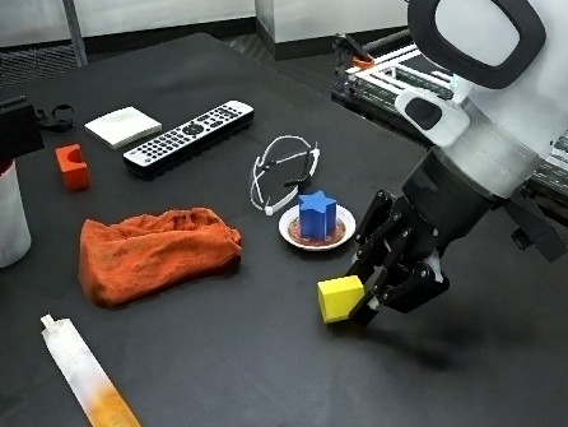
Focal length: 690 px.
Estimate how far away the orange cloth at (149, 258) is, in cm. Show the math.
True size ≈ 16.9 cm
Edges: (79, 266), (241, 248)
Size in pixels = √((241 − 79)² + (266 − 248)²) = 163 px
Distance = focal length × true size ÷ size in pixels = 690 × 16.9 ÷ 163 = 71.5 cm
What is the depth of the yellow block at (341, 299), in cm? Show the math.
True size ≈ 3.9 cm
Edges: (338, 279), (345, 318)
Size in pixels = √((345 − 338)² + (318 − 279)²) = 40 px
Distance = focal length × true size ÷ size in pixels = 690 × 3.9 ÷ 40 = 67.3 cm
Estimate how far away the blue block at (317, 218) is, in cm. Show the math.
True size ≈ 5.4 cm
Edges: (317, 191), (317, 239)
Size in pixels = 239 − 191 = 48 px
Distance = focal length × true size ÷ size in pixels = 690 × 5.4 ÷ 48 = 77.6 cm
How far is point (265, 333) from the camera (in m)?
0.660
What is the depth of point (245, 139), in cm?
96.4
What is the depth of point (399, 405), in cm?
58.9
